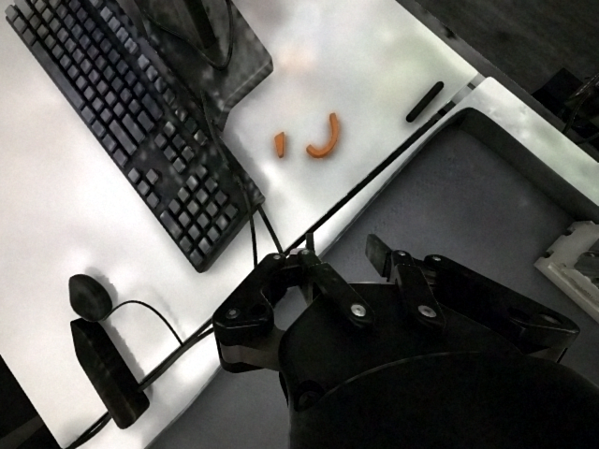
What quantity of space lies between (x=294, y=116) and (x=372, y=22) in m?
0.190

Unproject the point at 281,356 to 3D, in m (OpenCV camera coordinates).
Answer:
(-0.006, 0.045, 0.060)

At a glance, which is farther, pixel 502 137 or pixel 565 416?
pixel 502 137

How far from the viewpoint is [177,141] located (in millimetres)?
225

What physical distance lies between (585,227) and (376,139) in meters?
0.268

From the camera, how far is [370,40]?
0.267 meters

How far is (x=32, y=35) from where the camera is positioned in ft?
0.838

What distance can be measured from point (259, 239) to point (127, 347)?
0.729ft

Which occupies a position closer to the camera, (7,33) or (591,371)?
(591,371)

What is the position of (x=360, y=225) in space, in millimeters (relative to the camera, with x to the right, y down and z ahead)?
(82, 2, 238)

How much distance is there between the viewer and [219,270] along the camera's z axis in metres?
0.240

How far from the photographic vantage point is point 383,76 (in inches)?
10.28

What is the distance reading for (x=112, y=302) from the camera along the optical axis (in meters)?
0.240

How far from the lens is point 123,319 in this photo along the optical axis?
0.780ft

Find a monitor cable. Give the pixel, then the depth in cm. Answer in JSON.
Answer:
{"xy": [204, 58], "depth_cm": 24.5}

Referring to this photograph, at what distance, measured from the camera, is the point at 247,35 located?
0.838ft

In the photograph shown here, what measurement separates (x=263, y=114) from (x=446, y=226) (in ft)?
0.976

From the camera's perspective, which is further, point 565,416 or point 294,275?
point 294,275

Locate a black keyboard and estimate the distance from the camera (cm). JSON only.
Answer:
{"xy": [189, 183], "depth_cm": 22.1}

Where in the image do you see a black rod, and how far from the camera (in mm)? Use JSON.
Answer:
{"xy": [416, 112], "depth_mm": 241}
